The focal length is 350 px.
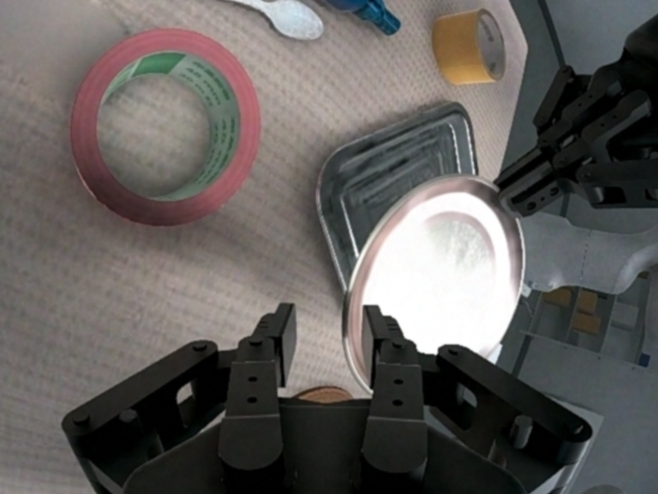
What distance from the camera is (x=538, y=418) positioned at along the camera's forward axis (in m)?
0.068

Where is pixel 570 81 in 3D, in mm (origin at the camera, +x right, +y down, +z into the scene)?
(151, -108, 167)

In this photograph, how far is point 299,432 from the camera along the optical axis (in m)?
0.071

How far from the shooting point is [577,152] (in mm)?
146

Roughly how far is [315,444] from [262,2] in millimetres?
258

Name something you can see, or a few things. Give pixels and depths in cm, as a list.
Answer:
- white plastic spoon [305, 24]: 23.5 cm
- yellow tape [467, 55]: 32.1 cm
- red tape [186, 55]: 15.1 cm

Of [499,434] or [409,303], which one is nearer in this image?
[499,434]

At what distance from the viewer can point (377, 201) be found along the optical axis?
1.065 ft

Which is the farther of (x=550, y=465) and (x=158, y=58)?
(x=158, y=58)

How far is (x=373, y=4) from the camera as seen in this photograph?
237mm

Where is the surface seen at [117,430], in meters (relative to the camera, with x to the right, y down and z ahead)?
(-0.054, 0.045, 0.068)

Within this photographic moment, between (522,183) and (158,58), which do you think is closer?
(158,58)

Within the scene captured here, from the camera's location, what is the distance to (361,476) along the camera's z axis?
55mm

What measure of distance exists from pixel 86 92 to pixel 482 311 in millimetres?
259

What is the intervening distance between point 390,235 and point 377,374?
0.093 meters

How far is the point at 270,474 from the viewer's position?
0.169 ft

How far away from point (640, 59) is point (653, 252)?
0.479 metres

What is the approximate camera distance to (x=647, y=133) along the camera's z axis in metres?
0.114
